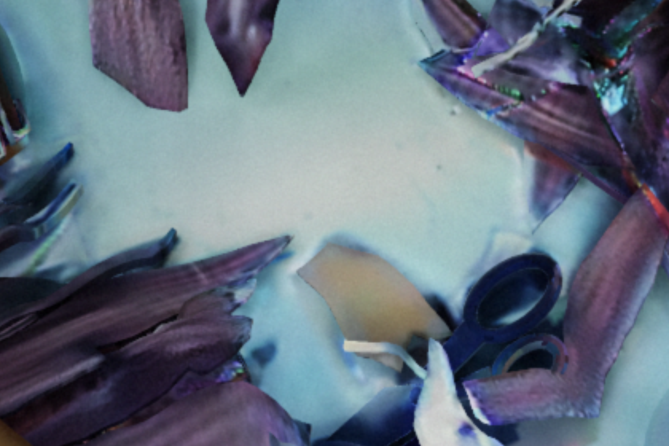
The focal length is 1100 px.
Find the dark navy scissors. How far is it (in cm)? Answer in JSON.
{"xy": [464, 349], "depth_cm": 67.6}
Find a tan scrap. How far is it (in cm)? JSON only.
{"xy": [370, 312], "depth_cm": 67.8}
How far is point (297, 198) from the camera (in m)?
0.703
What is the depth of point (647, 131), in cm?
70.3
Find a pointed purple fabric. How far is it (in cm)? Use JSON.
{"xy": [128, 301], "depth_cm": 63.7}
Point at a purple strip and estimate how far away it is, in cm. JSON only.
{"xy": [150, 23], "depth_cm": 70.9}
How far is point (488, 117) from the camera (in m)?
0.710
